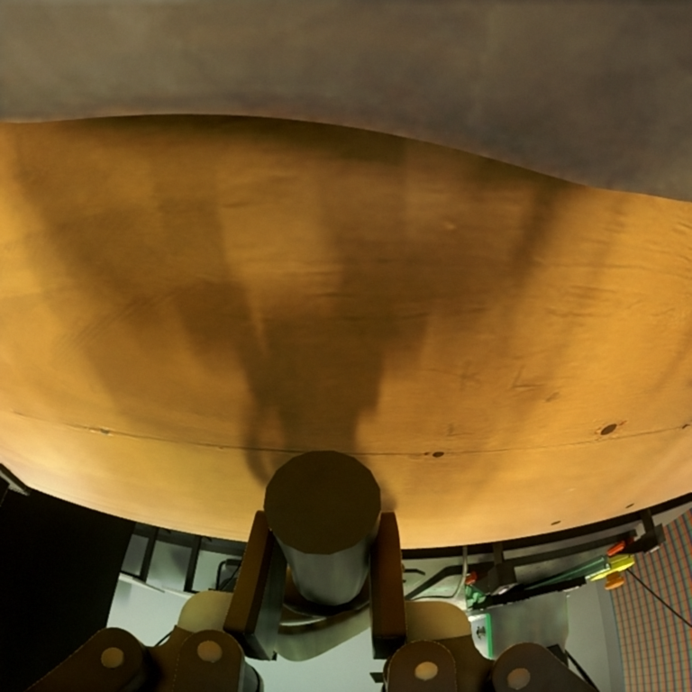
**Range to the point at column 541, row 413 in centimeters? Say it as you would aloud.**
eleven centimetres

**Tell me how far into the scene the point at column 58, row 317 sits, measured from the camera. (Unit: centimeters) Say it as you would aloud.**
nine centimetres

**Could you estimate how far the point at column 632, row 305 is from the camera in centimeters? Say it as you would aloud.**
eight centimetres

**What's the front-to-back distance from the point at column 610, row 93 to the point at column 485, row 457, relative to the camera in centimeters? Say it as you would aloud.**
eleven centimetres

